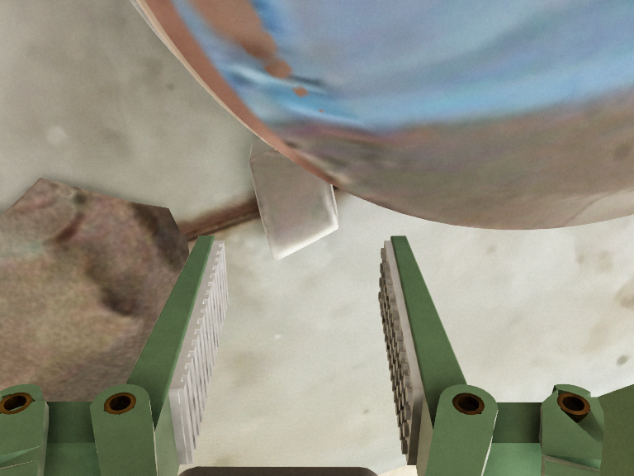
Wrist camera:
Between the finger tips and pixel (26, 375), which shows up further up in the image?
The finger tips

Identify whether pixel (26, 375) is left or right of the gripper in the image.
Left

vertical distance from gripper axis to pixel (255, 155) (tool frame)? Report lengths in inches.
Up 0.8 inches

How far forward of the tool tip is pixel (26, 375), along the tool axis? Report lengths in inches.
About 1.5 inches

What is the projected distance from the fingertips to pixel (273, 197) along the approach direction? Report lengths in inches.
About 1.9 inches

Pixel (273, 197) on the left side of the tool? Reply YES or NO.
YES

